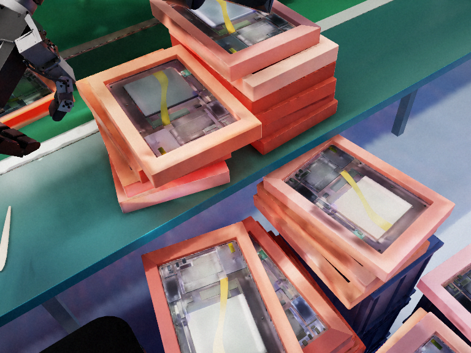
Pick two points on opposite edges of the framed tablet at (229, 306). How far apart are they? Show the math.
True span ≈ 16.7 cm
Edge pixels: (174, 325), (260, 296)
Apparent span = √((260 − 174)² + (325 − 296)²) = 91 px
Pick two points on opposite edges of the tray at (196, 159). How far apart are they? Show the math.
True span ≈ 22.3 cm
Edge pixels: (119, 134), (221, 85)
Apparent span = √((221 − 119)² + (134 − 85)²) = 113 px
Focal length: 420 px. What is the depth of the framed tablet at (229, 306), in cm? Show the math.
Distance from the camera = focal length × true span / apparent span = 420 × 16.7 / 91 = 77.1 cm
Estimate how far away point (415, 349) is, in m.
0.80
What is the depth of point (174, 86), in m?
0.84
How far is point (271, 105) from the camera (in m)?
0.83
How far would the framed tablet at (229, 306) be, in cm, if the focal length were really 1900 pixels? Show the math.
Distance from the camera = focal length × true span / apparent span = 1900 × 16.7 / 91 = 348.7 cm
